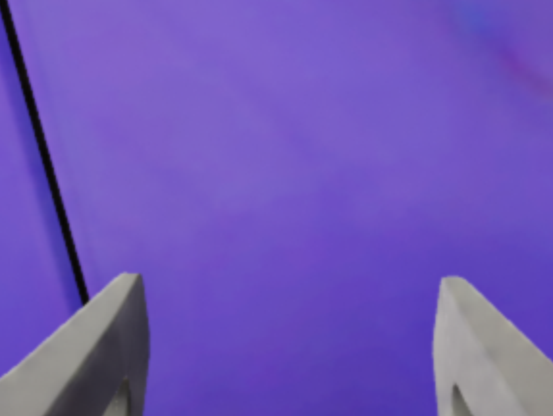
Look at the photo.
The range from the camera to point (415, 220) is 18 centimeters.
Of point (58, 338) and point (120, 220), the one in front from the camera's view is point (58, 338).
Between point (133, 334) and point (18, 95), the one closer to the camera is point (133, 334).
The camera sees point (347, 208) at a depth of 18 centimeters.
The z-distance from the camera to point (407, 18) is 17 centimeters.
